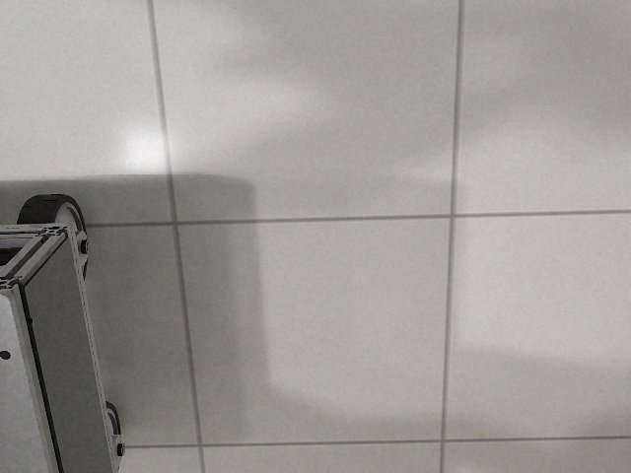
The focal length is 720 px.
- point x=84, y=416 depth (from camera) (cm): 79
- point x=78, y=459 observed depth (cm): 77
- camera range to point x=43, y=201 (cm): 93
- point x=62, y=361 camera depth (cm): 73
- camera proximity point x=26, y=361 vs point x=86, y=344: point x=26, y=361
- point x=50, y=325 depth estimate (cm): 70
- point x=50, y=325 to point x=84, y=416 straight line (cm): 14
